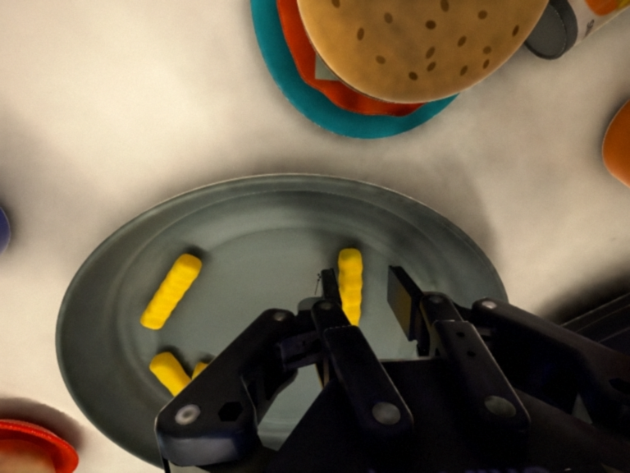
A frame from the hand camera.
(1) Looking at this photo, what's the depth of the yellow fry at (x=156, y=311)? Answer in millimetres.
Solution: 175
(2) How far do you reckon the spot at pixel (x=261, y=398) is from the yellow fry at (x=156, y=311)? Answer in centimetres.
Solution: 10.1
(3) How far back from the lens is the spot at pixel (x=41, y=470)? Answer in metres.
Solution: 0.230
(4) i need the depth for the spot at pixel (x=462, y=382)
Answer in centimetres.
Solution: 8.0
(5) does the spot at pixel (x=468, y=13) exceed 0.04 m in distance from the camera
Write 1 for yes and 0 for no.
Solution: 1
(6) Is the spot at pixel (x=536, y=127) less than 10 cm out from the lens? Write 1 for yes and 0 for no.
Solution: 0
